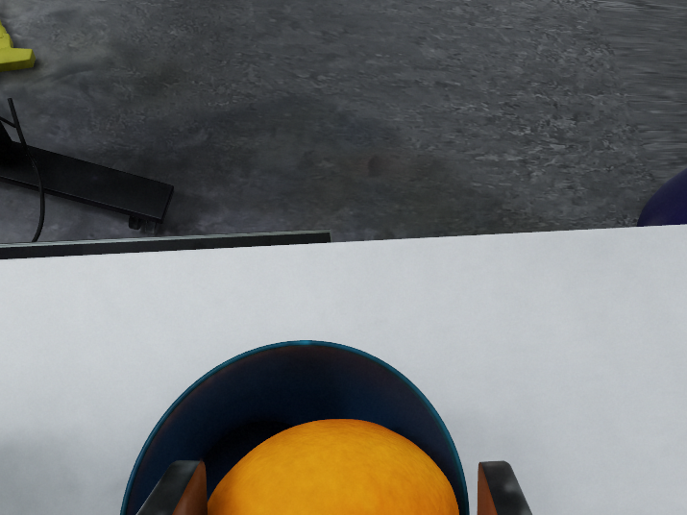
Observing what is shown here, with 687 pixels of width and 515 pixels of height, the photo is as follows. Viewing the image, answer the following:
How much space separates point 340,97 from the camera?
51.34 inches

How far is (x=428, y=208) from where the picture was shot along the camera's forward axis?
1.27m

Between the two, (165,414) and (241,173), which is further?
(241,173)

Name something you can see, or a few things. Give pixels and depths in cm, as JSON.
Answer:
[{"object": "yellow fixture", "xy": [6, 58], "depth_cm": 113.0}]

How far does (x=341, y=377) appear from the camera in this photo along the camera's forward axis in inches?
6.68

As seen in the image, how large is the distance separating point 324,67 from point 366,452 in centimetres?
126.9

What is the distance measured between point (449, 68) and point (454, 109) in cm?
10.9

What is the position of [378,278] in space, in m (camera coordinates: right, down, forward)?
(0.015, 0.008, 0.248)

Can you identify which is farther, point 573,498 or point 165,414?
point 573,498

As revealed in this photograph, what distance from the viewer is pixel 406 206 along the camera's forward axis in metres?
1.26

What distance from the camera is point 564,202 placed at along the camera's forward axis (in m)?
1.36

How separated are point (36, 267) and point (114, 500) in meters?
0.08

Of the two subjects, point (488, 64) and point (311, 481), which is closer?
point (311, 481)

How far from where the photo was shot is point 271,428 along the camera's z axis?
0.718ft

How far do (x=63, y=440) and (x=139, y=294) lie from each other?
53 millimetres

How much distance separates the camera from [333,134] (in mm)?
1271

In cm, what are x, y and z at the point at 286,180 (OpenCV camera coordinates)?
(-11.1, -15.6, 121.5)

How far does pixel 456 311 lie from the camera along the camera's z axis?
0.825 feet
